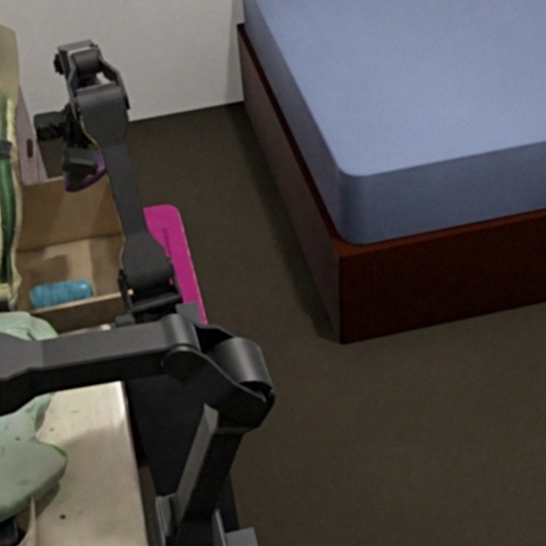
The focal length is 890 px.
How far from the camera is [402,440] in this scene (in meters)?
2.168

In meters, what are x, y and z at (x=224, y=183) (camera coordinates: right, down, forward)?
(-0.164, -0.300, 3.021)

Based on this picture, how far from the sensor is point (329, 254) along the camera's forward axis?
232.0 centimetres

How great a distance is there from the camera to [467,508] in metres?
2.011

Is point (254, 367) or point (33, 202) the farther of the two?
point (33, 202)

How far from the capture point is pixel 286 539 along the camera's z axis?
1980mm

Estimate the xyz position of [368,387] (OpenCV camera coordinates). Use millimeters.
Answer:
(248, 299, 2303)

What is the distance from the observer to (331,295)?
240.9 cm

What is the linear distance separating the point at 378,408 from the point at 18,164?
108.3 centimetres

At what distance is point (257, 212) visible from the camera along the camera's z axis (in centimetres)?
289.1

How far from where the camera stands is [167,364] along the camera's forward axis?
2.618ft

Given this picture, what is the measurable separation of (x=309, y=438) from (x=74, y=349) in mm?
1468

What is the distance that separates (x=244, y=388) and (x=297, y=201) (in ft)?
6.079

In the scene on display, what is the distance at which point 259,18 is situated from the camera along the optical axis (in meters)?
2.801

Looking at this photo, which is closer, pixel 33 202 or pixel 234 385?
pixel 234 385

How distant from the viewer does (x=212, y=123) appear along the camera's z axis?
3.312 metres

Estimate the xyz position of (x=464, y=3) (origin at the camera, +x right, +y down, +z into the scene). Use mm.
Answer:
(569, -801, 2699)

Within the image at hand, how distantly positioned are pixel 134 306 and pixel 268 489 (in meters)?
0.887

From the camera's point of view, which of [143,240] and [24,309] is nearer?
[143,240]

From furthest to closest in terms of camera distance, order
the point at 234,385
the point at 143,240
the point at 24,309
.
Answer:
the point at 24,309
the point at 143,240
the point at 234,385

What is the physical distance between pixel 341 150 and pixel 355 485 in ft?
2.635

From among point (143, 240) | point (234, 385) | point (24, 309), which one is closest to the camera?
point (234, 385)

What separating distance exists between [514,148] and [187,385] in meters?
1.528
